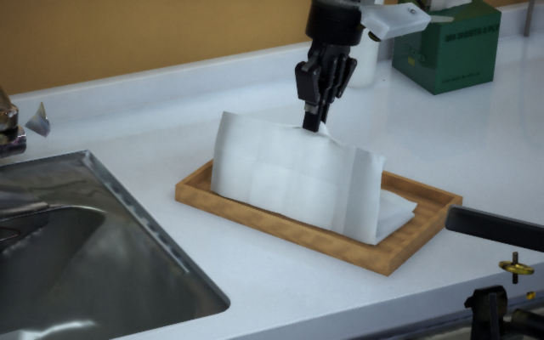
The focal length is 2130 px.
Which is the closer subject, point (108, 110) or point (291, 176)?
point (291, 176)

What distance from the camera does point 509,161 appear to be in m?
3.053

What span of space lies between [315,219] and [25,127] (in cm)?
43.0

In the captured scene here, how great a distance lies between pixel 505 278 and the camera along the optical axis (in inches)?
109.75

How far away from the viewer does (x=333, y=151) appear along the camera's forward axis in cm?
280.6

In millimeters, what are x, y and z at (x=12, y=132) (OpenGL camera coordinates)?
(-318, 46, -2612)

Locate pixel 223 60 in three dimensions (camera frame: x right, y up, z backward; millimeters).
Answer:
(-73, 163, -3179)

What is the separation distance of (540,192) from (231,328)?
57.7 cm

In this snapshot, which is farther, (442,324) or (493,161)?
(493,161)

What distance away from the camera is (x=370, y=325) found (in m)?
2.706

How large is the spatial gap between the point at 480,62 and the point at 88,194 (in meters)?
0.683

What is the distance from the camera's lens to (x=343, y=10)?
273.7 centimetres

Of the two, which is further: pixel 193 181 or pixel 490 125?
pixel 490 125

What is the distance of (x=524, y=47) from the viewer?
3400mm

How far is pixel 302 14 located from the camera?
10.581 ft

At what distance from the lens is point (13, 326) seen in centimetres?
292.8

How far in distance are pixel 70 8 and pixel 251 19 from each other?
303 millimetres
